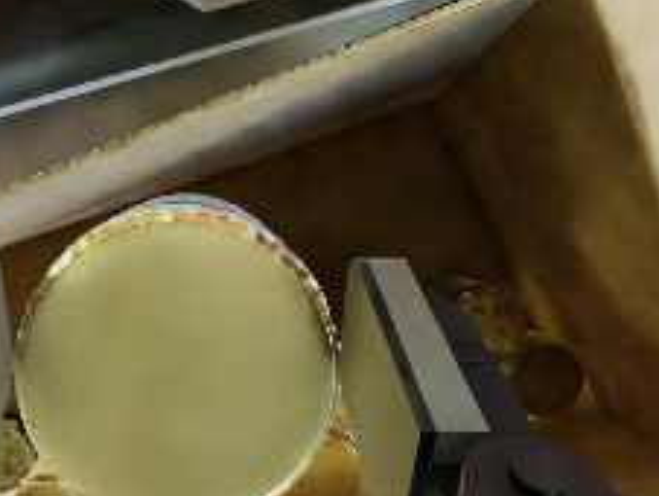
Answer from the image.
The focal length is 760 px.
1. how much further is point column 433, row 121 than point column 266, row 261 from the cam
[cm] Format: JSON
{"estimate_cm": 46.1}
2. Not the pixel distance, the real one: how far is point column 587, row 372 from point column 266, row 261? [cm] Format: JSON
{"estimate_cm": 45.8}
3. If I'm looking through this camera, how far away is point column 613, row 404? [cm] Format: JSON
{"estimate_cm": 50.7}
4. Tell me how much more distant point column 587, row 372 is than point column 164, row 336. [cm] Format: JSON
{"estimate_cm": 41.8}
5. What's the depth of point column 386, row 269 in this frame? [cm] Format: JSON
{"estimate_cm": 10.1}
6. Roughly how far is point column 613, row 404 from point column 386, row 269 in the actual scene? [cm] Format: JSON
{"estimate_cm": 44.8}
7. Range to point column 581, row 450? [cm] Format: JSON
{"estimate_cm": 48.1}
